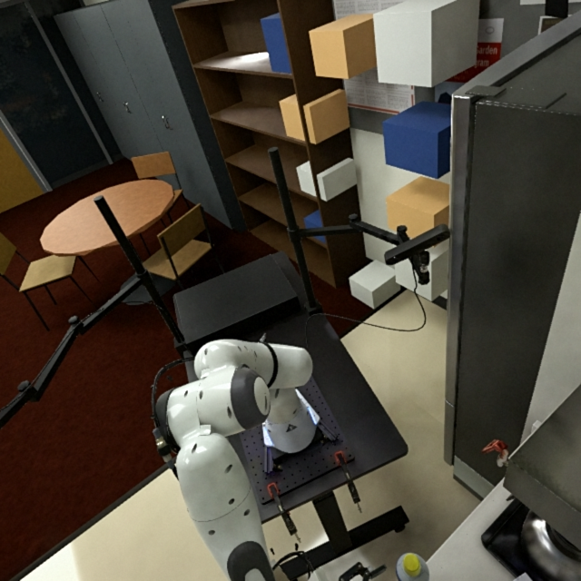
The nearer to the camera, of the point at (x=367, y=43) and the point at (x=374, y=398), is the point at (x=374, y=398).
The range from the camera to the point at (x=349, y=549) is 5.6 feet.
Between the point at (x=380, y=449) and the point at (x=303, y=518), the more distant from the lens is the point at (x=303, y=518).
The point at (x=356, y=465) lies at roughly 4.0 feet from the camera.
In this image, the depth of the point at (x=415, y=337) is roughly 8.4 feet.
